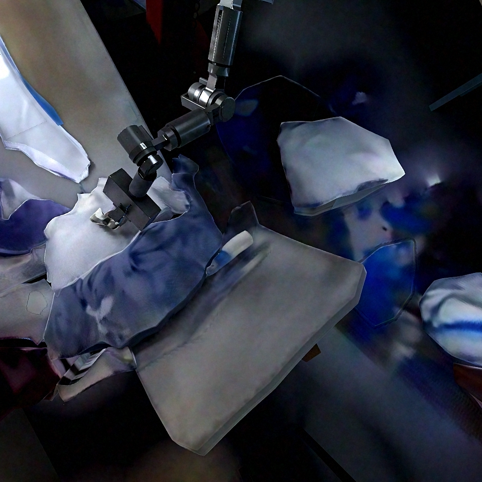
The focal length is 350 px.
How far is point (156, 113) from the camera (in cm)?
161.4
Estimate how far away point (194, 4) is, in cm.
125.8
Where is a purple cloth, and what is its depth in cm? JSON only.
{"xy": [18, 229], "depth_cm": 100.5}
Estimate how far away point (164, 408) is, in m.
0.898
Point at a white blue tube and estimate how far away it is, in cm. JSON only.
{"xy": [232, 247], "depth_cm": 111.9}
